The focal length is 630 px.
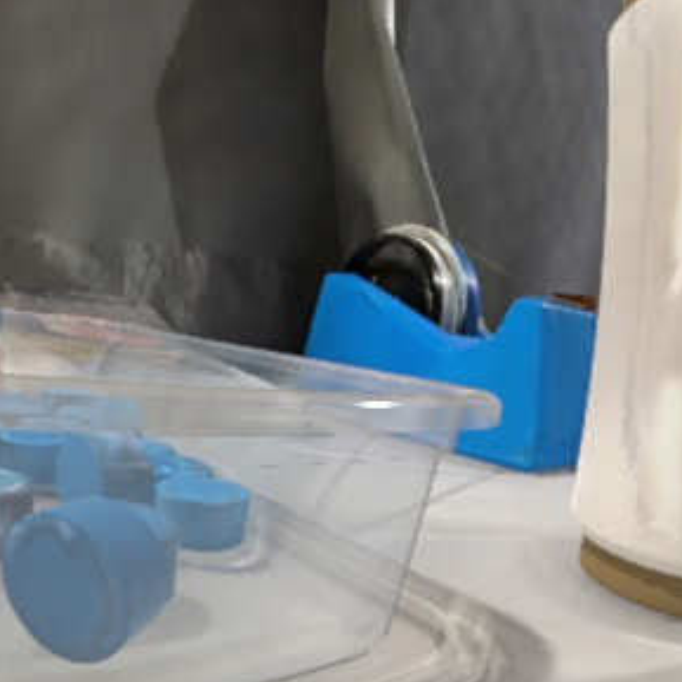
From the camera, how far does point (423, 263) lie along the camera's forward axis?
1.002 ft

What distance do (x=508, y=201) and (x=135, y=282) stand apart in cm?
69.5

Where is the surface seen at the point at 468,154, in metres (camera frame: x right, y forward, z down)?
(0.193, 0.910, -0.283)

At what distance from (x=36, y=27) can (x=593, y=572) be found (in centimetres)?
47.6

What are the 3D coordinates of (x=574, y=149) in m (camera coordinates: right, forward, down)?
(0.445, 1.104, -0.365)

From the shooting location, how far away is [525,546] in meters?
0.140

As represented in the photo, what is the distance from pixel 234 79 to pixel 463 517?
1.493ft

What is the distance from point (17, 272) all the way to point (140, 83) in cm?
17.5

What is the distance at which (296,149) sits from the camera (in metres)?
0.555

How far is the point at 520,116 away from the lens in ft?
3.242

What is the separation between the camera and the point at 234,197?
518mm

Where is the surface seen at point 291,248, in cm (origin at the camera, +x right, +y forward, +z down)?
(-4.5, 56.3, -8.3)

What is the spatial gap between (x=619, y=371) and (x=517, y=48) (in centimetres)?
103.3

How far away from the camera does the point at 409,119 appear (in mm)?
491

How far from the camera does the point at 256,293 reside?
542mm

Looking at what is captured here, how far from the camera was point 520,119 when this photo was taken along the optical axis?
3.243 feet

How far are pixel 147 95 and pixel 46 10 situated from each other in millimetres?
108

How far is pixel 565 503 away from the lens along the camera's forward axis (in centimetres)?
18.5
